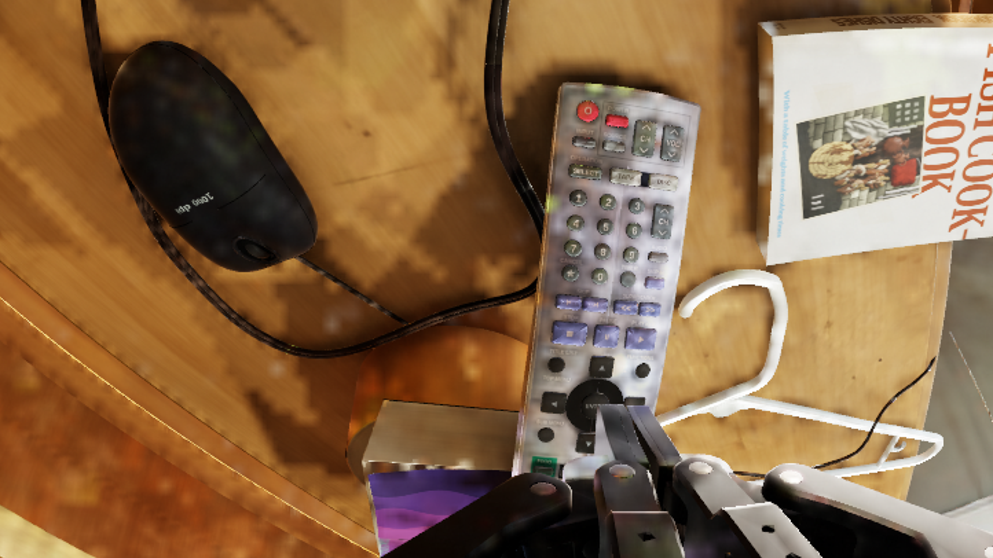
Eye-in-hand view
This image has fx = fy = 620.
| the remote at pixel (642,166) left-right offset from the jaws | 0.016 m to the right |
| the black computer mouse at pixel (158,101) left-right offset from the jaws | 0.151 m to the left |
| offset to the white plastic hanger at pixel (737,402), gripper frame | 0.110 m to the right / 0.057 m down / 0.164 m forward |
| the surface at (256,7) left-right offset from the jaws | 0.117 m to the left |
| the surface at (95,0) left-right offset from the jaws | 0.180 m to the left |
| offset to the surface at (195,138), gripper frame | 0.139 m to the left / 0.088 m up / 0.049 m forward |
